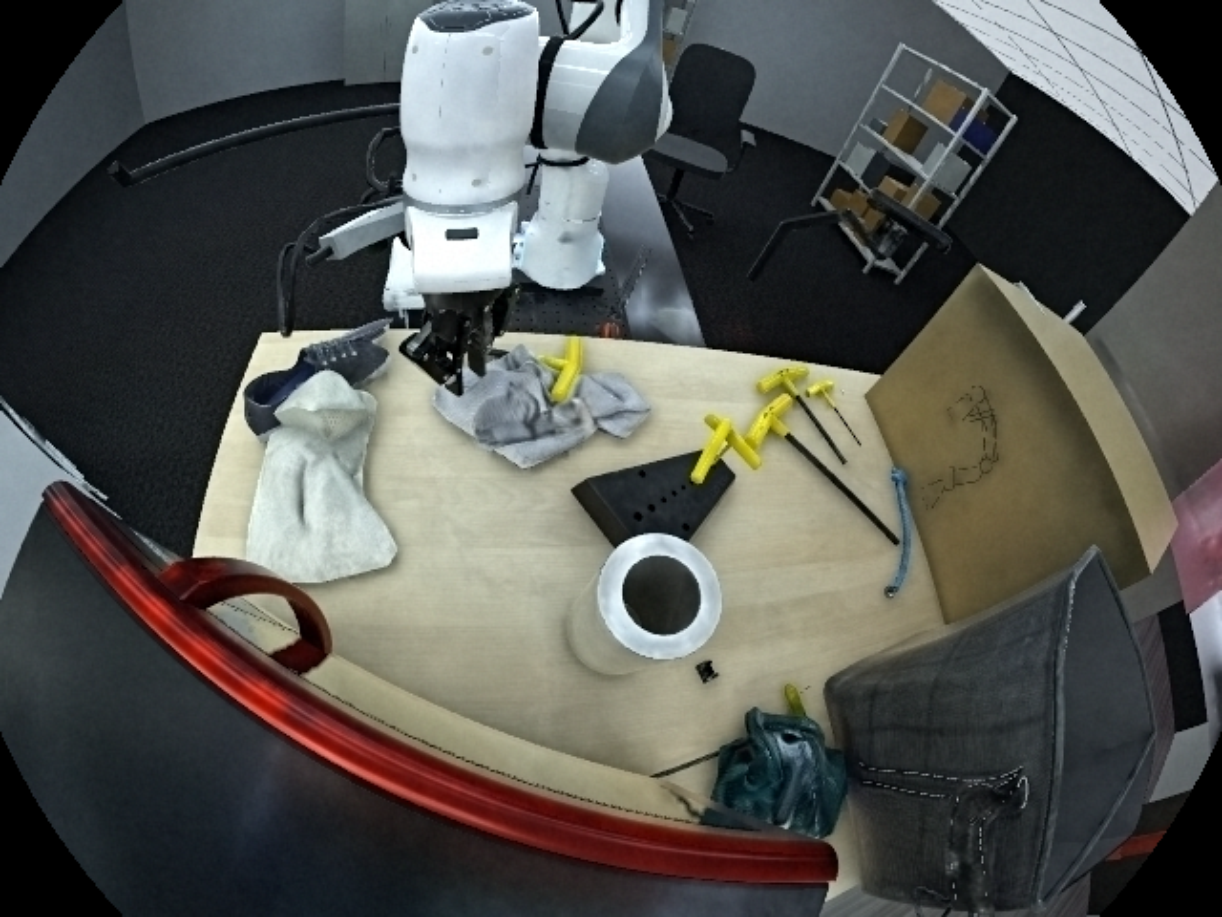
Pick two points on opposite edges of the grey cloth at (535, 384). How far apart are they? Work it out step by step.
Actual span ≈ 14.3 cm
Edges: (524, 345), (557, 455)
Apparent span = √((557 - 524)² + (455 - 345)²) = 115 px
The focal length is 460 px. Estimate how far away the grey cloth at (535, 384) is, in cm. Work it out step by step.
Depth = focal length · actual span / apparent span = 460 · 14.3 / 115 = 57.2 cm
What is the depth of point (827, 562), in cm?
56.8
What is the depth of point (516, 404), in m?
0.539
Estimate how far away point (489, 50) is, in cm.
17.5
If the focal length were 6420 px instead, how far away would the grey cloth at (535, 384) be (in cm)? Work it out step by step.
Depth = focal length · actual span / apparent span = 6420 · 14.3 / 115 = 798.3 cm
